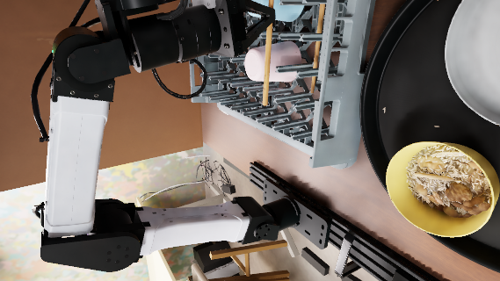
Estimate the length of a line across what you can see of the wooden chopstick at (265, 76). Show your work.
Physical size ≈ 11.5 cm
Edge pixels: (264, 105), (269, 24)
Apparent size = √((269 − 264)² + (105 − 24)²) = 81 px
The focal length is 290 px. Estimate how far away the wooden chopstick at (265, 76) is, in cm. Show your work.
Depth = focal length × physical size ÷ apparent size = 290 × 11.5 ÷ 81 = 41.2 cm
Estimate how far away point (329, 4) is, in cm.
37.4
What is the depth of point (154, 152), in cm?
102.9
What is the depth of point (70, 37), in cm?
27.4
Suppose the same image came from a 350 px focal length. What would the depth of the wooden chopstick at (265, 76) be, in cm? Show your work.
Depth = focal length × physical size ÷ apparent size = 350 × 11.5 ÷ 81 = 49.7 cm
